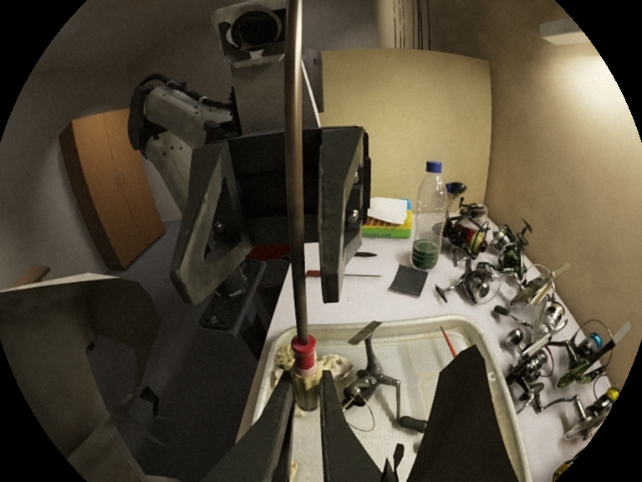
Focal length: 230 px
What depth does the camera see the tissue pack at pixel 404,230 at? (in meters) Answer: 0.548
Which of these two is further from the camera: point 187,334, the small black reel at pixel 530,366? Answer: point 187,334
What distance separates point 437,320 from the camera? (in meters) Answer: 0.310
Depth of point 491,210 from the viewer? (in meters) Answer: 0.589
What's the depth of the silver white reel at pixel 547,319 in this frame? (in meters) Answer: 0.234
